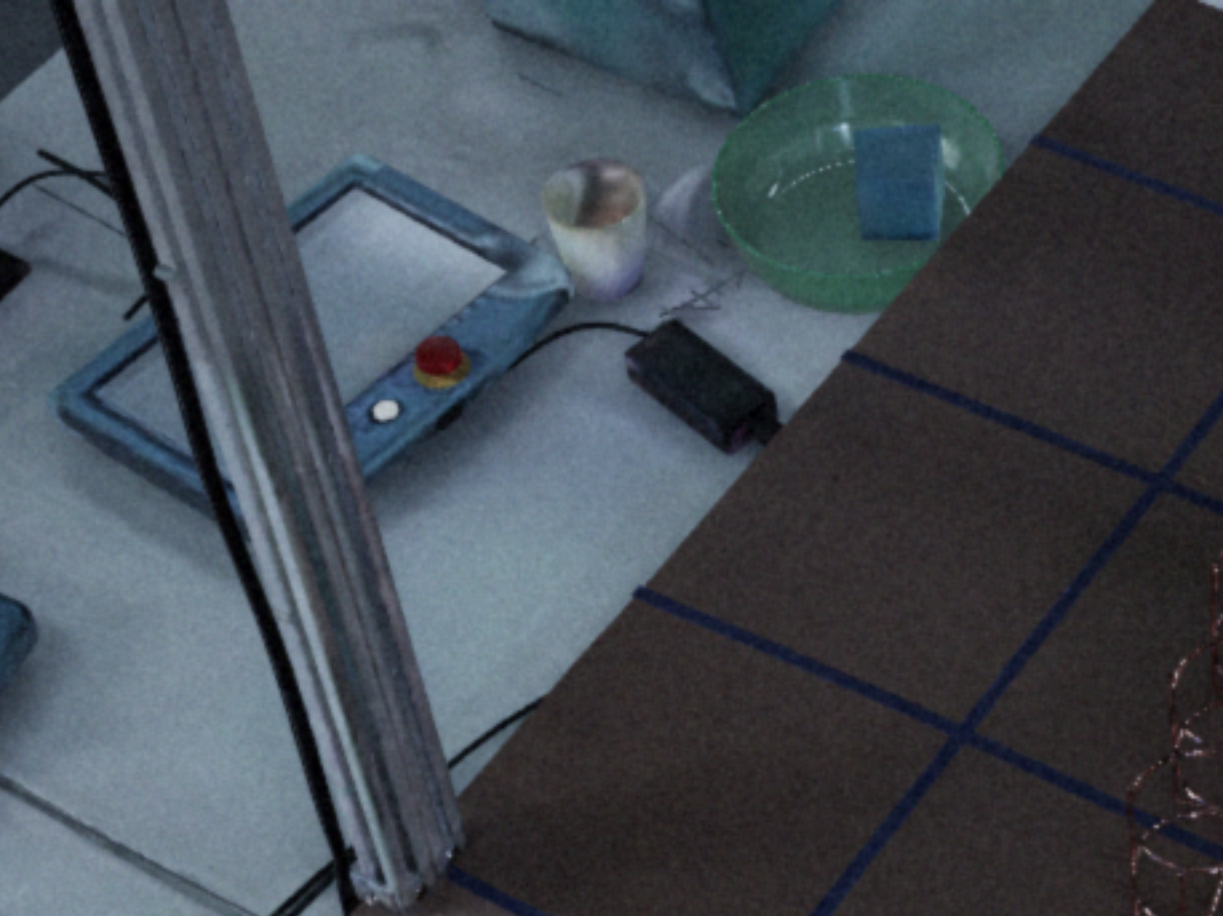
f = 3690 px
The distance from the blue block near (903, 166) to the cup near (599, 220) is 0.7 feet.
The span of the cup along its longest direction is 0.3 feet.
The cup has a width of 0.2 feet.
